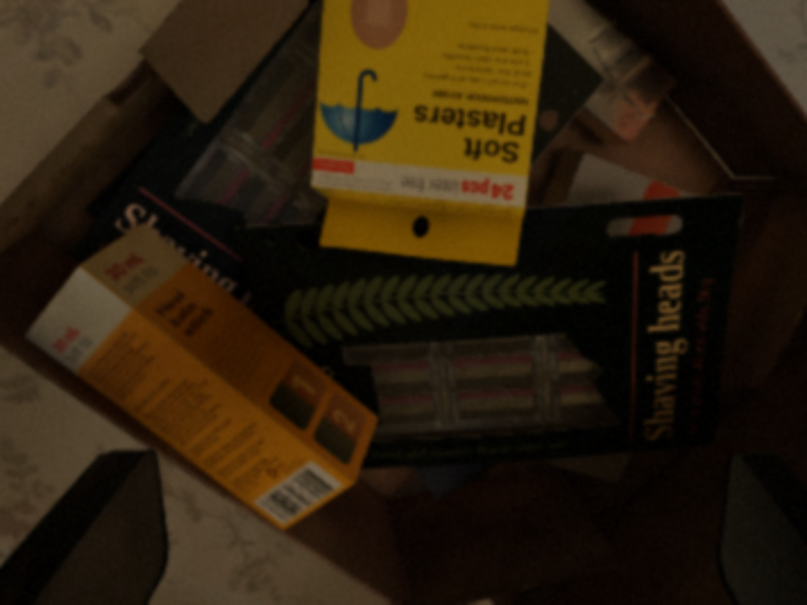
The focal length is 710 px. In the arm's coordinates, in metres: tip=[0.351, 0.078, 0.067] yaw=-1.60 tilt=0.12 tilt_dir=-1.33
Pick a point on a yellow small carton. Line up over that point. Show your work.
Yellow small carton: pixel (395, 78)
Spot straight below the gripper: (394, 249)
Gap right in the picture ≈ 0.001 m
Gap up in the picture ≈ 0.064 m
Picture right, in the arm's axes = (cos(yaw), sin(yaw)) = (cos(-1.60), sin(-1.60)) = (-0.029, -1.000)
Picture up, in the arm's axes = (-sin(yaw), cos(yaw)) = (1.000, -0.029)
Move = gap right * picture right + gap up * picture up = 0.001 * (-0.029, -1.000) + 0.064 * (1.000, -0.029) = (0.064, -0.003) m
New position = tip + move = (0.351, 0.078) + (0.064, -0.003) = (0.415, 0.075) m
Length of the move = sqrt(0.064^2 + (-0.003)^2) = 0.064 m
Already lined up (within 0.02 m)? 0.064 >= 0.02, so no
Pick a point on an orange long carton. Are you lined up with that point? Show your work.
Orange long carton: pixel (150, 318)
Spot straight below the gripper: (394, 249)
Gap right in the picture ≈ -0.090 m
Gap up in the picture ≈ -0.022 m
Picture right, in the arm's axes = (cos(yaw), sin(yaw)) = (cos(-1.60), sin(-1.60)) = (-0.029, -1.000)
Picture up, in the arm's axes = (-sin(yaw), cos(yaw)) = (1.000, -0.029)
Move = gap right * picture right + gap up * picture up = -0.090 * (-0.029, -1.000) + (-0.022) * (1.000, -0.029) = (-0.019, 0.091) m
New position = tip + move = (0.351, 0.078) + (-0.019, 0.091) = (0.332, 0.169) m
Length of the move = sqrt((-0.019)^2 + 0.091^2) = 0.093 m
Lined up (within 0.02 m)? 0.093 >= 0.02, so no
